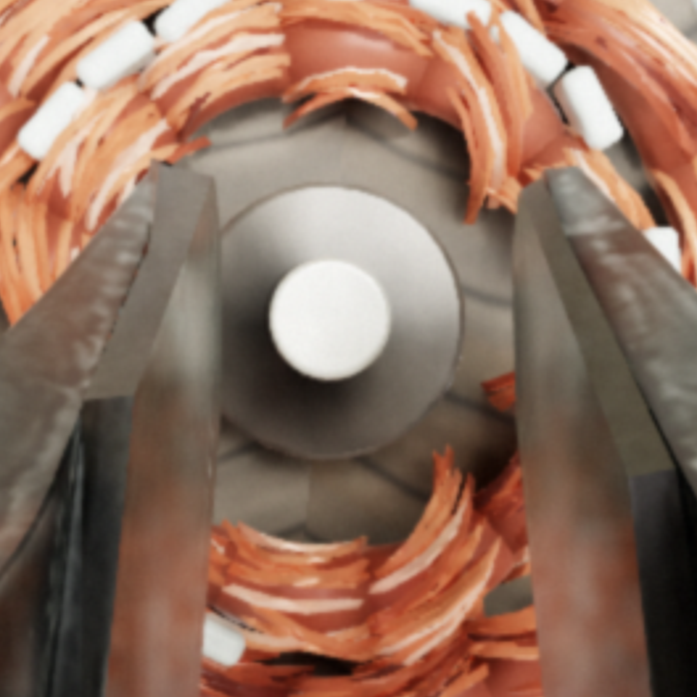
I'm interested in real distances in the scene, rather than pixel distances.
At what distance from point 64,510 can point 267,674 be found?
7.6 centimetres

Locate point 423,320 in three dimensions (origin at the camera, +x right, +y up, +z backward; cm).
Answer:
(0.6, 0.2, -16.6)

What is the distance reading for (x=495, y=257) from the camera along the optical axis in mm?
171

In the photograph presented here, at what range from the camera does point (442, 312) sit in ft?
0.544

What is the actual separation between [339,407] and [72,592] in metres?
0.074

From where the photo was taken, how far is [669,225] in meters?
0.172

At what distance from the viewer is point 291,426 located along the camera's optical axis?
166mm

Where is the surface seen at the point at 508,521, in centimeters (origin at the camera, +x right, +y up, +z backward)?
(1.3, -1.5, -16.4)

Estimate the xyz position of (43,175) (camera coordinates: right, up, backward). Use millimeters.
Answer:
(-26, 15, -162)

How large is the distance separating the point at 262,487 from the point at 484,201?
1.25 inches

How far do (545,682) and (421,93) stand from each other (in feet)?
0.178

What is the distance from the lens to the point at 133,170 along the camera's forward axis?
0.529 feet

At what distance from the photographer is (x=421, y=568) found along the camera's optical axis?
6.34 inches

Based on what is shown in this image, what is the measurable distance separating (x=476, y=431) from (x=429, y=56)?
3.3cm

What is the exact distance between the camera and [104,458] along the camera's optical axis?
0.096m

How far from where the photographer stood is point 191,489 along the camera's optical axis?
0.428 feet

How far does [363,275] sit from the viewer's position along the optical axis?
0.148m
